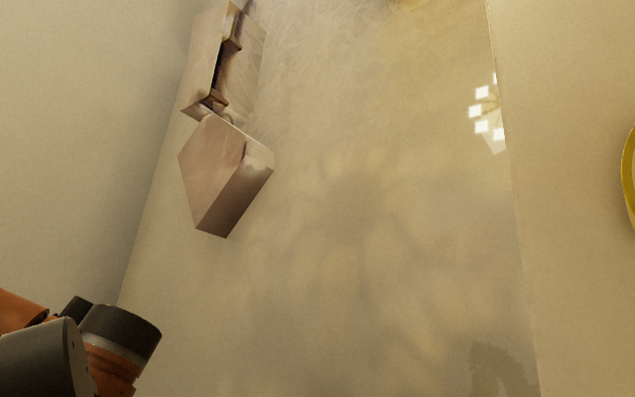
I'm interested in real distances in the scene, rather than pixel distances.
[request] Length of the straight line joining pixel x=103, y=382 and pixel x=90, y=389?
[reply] Around 192 mm.
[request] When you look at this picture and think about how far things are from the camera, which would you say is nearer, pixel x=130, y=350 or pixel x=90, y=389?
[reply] Pixel x=90, y=389.
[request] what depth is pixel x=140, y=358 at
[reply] Around 447 mm.
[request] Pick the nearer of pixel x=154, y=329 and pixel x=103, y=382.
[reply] Pixel x=103, y=382.
